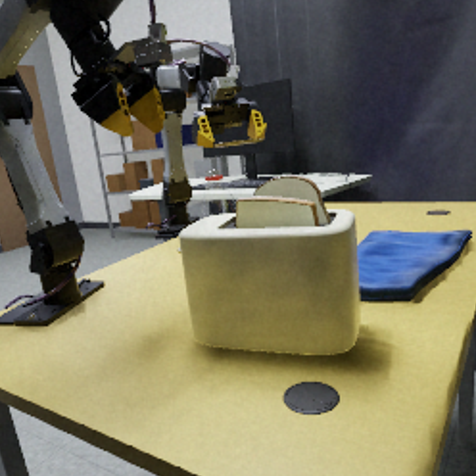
Question: I'm curious how wide the white toaster is. Measure in inches.
Answer: 8.5

Question: How far are the blue towel seen at (407,254) and the bread slice seen at (277,215) from each other in inches?
Answer: 15.4

Question: How far does the white toaster lie from the point of view of this shot in inches?
Answer: 20.7

